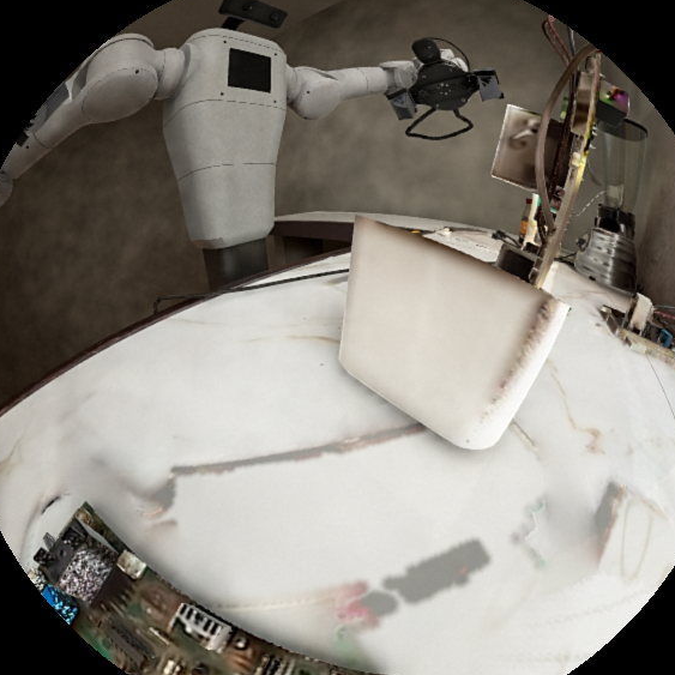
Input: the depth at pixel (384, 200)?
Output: Approximately 1328 mm.
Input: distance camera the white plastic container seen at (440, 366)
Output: Maybe 101 mm.
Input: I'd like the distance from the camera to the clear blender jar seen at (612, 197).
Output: It's roughly 313 mm from the lens.
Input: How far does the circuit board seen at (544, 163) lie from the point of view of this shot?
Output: That's 84 mm.
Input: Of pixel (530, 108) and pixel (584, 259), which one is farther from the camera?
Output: Pixel (530, 108).
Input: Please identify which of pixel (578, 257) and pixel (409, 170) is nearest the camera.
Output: Looks like pixel (578, 257).
